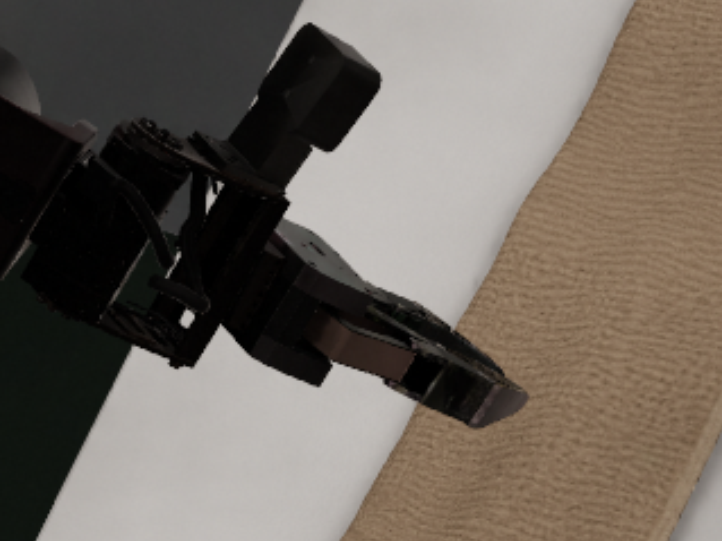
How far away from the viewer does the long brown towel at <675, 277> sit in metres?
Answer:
roughly 3.79 metres
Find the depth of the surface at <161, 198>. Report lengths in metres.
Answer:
roughly 3.40 metres
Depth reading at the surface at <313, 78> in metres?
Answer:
roughly 3.42 metres
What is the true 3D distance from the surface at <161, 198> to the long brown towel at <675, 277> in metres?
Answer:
roughly 0.48 metres
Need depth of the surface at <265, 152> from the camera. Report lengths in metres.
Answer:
roughly 3.42 metres
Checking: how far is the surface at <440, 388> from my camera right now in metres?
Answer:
roughly 3.49 metres
